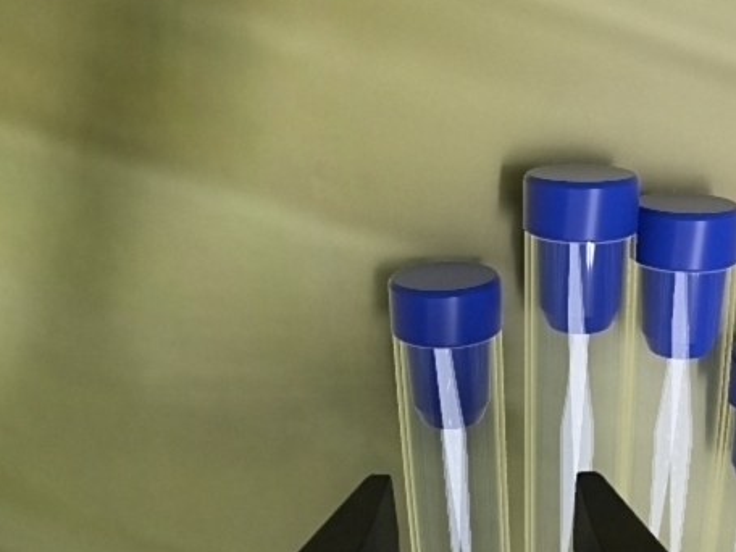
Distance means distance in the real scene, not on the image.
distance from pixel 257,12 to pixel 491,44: 3.5 centimeters
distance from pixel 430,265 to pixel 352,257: 1.2 centimeters
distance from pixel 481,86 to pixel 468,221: 2.0 centimeters
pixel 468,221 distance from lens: 12.6 centimeters
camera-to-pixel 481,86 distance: 12.0 centimeters
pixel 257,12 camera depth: 12.1 centimeters
